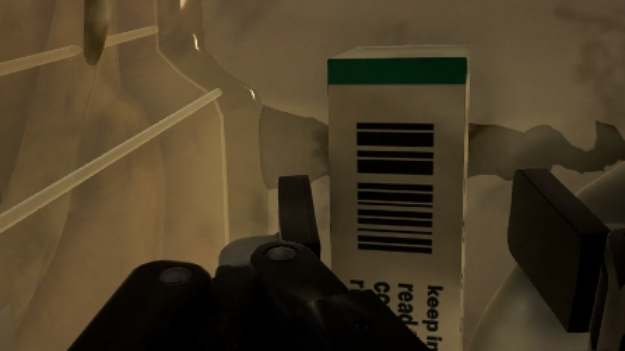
farthest of the spot at column 126, row 315 and the spot at column 392, row 249:
The spot at column 392, row 249.
dist the spot at column 575, row 218 to the spot at column 126, row 315:
88 mm.
point-to-point distance the spot at column 572, row 147–the spot at column 294, row 277:
121 mm.
foreground pick, the spot at column 297, row 185 vs the spot at column 572, row 147:
The spot at column 297, row 185.
depth gap the spot at column 436, row 56 vs the spot at column 294, row 277:
47 mm.
